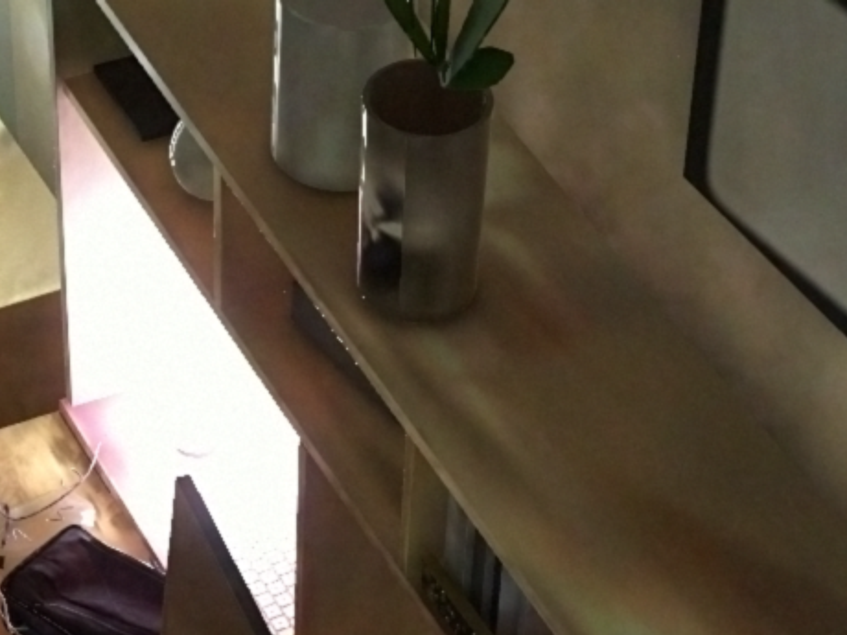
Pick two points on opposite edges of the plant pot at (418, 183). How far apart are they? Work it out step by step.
Physical size: about 10.8 cm
Edge pixels: (361, 145), (487, 166)
Apparent size = sqrt((487 - 361)^2 + (166 - 145)^2) = 128 px
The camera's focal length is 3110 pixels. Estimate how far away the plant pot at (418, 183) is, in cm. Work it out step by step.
Distance = focal length * physical size / apparent size = 3110 * 10.8 / 128 = 262.4 cm
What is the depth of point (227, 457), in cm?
357.9
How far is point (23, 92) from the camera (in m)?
4.44
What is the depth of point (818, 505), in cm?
256.1
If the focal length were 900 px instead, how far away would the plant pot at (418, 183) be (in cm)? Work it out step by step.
Distance = focal length * physical size / apparent size = 900 * 10.8 / 128 = 75.9 cm
